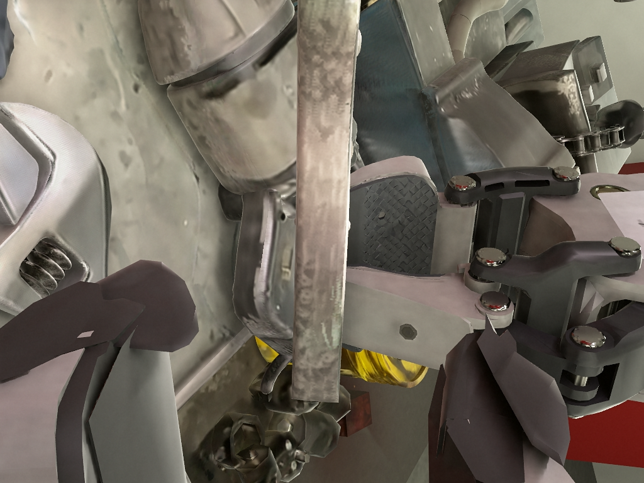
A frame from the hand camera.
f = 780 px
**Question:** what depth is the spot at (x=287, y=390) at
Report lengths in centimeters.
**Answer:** 173.8

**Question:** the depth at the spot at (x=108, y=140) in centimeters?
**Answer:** 43.1

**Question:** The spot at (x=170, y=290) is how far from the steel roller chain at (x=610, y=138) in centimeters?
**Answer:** 76.9

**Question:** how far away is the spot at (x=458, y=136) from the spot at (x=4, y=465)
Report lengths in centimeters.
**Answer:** 47.9

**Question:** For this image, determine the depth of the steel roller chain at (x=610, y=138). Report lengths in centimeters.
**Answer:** 78.8

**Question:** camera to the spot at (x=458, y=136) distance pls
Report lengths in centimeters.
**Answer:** 52.8

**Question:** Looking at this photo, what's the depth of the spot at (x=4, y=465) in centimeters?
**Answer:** 7.5

